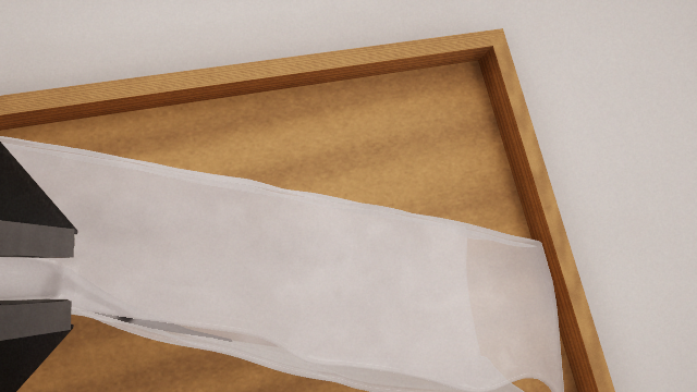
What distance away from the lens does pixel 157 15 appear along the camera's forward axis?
1.130ft

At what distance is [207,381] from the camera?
30.3 centimetres

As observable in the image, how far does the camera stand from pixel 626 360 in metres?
0.363

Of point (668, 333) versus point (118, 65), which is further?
point (668, 333)

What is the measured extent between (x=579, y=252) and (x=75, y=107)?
24.2 cm

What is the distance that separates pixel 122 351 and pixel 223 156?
91 millimetres

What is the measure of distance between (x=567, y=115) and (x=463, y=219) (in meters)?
0.088

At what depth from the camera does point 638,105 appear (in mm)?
402

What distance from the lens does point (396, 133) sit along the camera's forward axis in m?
0.352

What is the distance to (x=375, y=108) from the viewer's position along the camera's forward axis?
0.352m

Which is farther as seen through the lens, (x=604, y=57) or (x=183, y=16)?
(x=604, y=57)

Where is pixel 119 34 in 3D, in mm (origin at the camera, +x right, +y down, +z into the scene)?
(-103, -73, 338)

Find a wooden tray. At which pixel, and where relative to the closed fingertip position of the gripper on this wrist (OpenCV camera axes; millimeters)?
(511,117), offset (148, -55, 196)

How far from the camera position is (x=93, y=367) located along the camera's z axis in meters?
0.294

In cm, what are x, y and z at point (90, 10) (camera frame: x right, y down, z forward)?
(-11.5, -8.3, 33.7)

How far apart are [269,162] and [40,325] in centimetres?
19.3

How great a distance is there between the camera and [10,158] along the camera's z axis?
0.136 m

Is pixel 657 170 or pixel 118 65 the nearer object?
pixel 118 65
